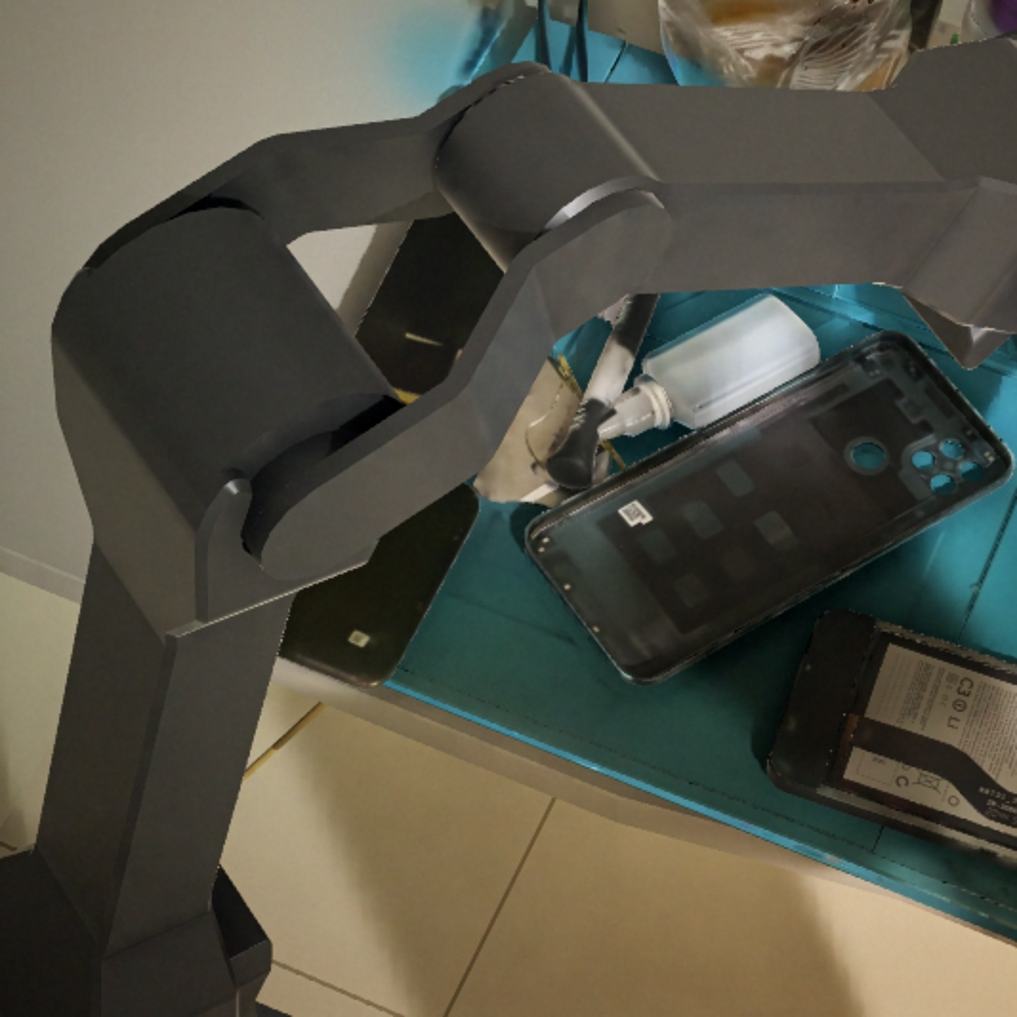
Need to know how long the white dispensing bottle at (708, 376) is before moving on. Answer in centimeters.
6.0

